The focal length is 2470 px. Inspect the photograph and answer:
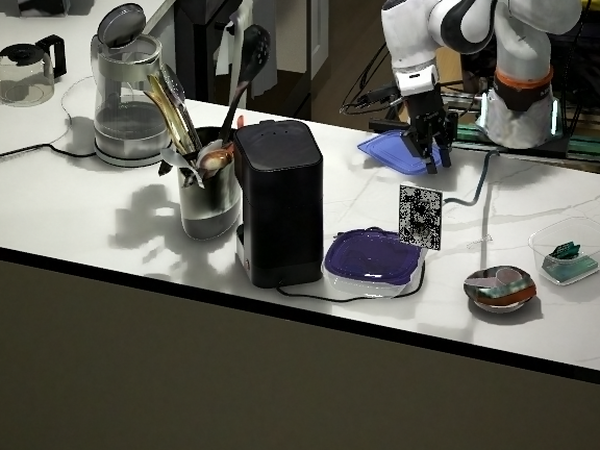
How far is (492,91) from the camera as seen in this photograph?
522.2cm

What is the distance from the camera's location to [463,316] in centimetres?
445.0

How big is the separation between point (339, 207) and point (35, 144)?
0.652 m

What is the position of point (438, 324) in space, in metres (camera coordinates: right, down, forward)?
(0.247, 0.178, 4.428)

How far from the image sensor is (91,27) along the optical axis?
5376 millimetres

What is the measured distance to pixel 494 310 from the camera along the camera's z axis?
4.445m

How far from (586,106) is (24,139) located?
1245 mm

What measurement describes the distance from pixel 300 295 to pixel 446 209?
1.341 feet

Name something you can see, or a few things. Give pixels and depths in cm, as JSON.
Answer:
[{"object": "clear food container", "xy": [578, 233], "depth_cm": 461.3}, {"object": "purple lid", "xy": [347, 256], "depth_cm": 452.6}, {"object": "coffee carafe", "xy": [31, 72], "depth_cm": 504.4}, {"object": "coffee machine", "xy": [292, 208], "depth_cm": 444.4}]

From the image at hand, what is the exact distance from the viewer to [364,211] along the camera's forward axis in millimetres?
4745

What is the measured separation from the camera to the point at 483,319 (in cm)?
444.1

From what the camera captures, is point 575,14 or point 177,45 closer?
point 575,14

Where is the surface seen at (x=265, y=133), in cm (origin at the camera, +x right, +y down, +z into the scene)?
(-6.4, -16.6, 449.6)

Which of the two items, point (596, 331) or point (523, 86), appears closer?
point (596, 331)

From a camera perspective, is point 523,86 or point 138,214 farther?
point 523,86

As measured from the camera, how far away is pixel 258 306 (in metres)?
4.501

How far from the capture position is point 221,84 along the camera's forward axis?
581.6 cm

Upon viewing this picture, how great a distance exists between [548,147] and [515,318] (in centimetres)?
84.6
